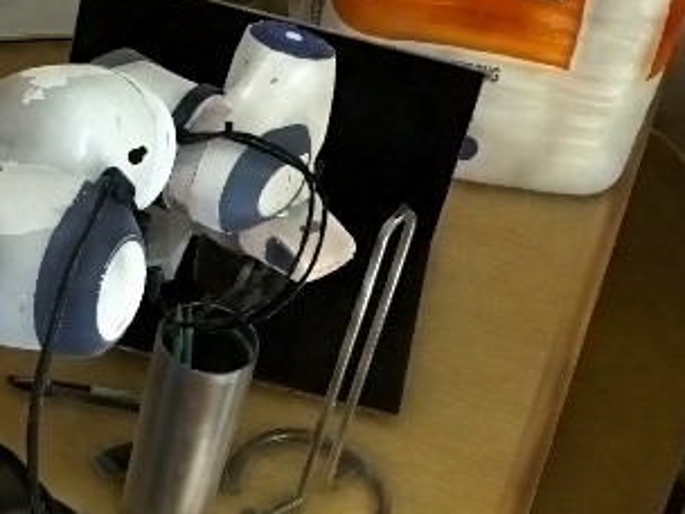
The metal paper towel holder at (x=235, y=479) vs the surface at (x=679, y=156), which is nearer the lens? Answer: the metal paper towel holder at (x=235, y=479)
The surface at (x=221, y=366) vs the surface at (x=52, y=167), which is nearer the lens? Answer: the surface at (x=52, y=167)
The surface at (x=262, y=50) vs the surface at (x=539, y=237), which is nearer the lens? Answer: the surface at (x=262, y=50)
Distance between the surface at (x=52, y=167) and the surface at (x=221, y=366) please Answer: 0.45 metres
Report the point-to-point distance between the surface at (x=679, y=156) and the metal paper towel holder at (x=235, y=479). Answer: 0.75 metres
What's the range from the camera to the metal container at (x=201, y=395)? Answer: 2.68 metres
